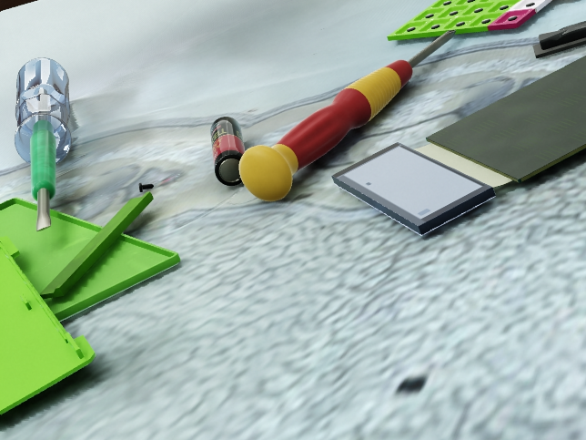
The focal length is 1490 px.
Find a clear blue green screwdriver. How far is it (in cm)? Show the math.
Position in the image: (49, 109)
Edge pixels: (14, 144), (70, 144)
Size in the image = 70 - 14 = 56 px
Physical size ≈ 2.0 cm
Distance = focal length × physical size / size in the image = 1490 × 2.0 / 56 = 53.2 cm
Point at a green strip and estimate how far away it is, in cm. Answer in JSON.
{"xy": [82, 261], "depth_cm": 41.8}
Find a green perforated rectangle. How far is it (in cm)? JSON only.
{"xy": [465, 15], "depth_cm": 53.1}
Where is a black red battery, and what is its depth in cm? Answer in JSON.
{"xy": [230, 132], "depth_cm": 47.2}
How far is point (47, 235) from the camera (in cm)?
46.4
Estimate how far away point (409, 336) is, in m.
0.327
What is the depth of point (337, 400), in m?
0.311
